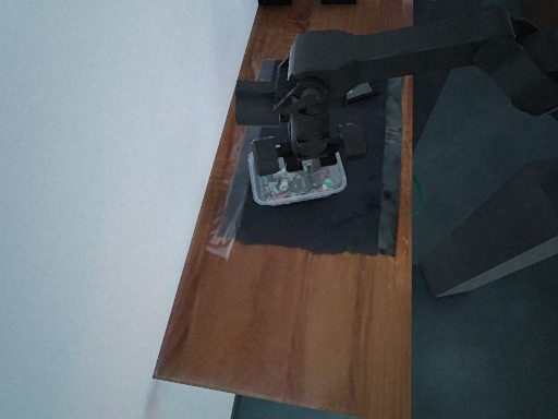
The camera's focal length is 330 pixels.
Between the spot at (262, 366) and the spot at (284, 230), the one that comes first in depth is the spot at (262, 366).
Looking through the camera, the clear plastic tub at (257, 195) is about 59.9 centimetres away.
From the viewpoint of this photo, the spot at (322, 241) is 60.4 centimetres away.
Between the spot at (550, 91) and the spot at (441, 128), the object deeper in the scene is the spot at (441, 128).
